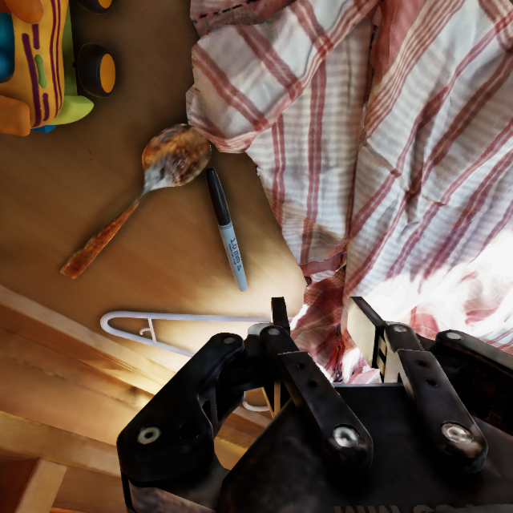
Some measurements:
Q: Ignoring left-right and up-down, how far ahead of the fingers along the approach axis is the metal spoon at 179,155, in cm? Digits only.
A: 8.2
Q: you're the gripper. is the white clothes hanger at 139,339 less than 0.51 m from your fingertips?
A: Yes.
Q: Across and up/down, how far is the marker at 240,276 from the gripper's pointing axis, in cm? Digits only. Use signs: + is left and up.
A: +5.0, -2.0
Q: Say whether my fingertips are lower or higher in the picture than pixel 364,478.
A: Higher.
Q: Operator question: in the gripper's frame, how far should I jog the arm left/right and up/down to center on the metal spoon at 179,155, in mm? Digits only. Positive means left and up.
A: +92, +90
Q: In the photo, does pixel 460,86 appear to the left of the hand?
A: No.
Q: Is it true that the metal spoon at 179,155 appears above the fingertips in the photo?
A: Yes.
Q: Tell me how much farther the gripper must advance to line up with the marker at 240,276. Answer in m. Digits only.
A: 0.122
